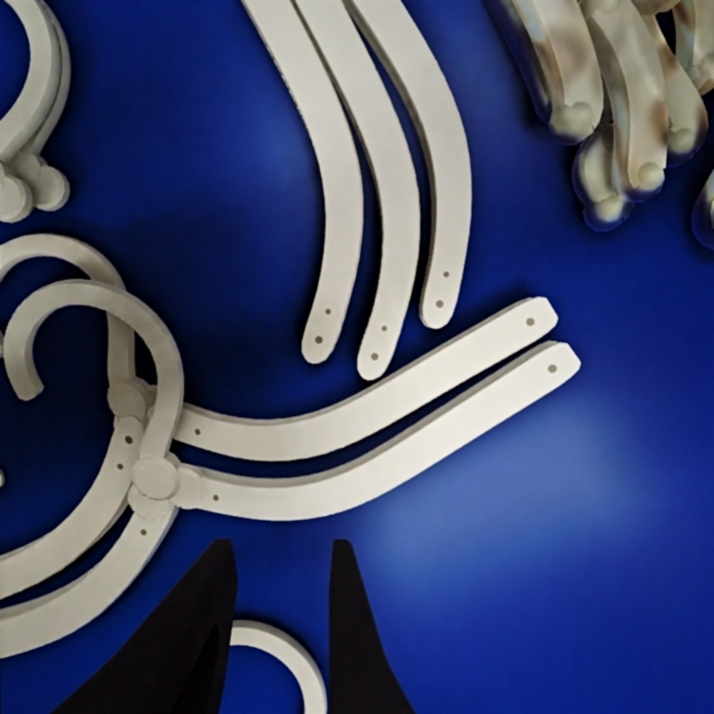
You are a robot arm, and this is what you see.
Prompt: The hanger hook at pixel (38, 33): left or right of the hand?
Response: Relative to my fingers, the hanger hook at pixel (38, 33) is on my left.

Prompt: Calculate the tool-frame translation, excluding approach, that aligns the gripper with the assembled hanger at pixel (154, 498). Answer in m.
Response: To center the assembled hanger at pixel (154, 498) on the tool axis, the gripper moves 0.045 meters to the left and 0.025 meters down.

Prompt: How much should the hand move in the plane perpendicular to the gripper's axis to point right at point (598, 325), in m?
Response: Lining up the fingers on point (598, 325) means moving them 0.090 meters to the right and 0.016 meters up.

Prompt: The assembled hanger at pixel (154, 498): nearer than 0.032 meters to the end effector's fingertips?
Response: No.

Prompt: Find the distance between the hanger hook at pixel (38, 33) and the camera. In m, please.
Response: The hanger hook at pixel (38, 33) sits 0.142 meters from the camera.

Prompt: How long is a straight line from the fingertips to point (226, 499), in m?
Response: Straight-line range from the fingertips to point (226, 499): 0.056 meters.

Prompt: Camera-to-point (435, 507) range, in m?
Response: The range from the camera to point (435, 507) is 0.167 meters.

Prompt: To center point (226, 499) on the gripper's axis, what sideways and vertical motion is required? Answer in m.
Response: To line the gripper up with point (226, 499) in its own frame, it should move 0.025 meters to the left and 0.027 meters down.

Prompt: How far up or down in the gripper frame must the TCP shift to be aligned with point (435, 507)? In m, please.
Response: The up/down offset of point (435, 507) from the tool axis, in gripper coordinates, is 0.037 meters down.

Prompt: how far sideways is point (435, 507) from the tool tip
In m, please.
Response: The horizontal offset in the image from the tool tip to point (435, 507) is 0.040 meters to the right.

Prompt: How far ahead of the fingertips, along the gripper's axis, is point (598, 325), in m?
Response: Point (598, 325) lies ahead of the gripper tips, along the gripper axis, by 0.074 meters.

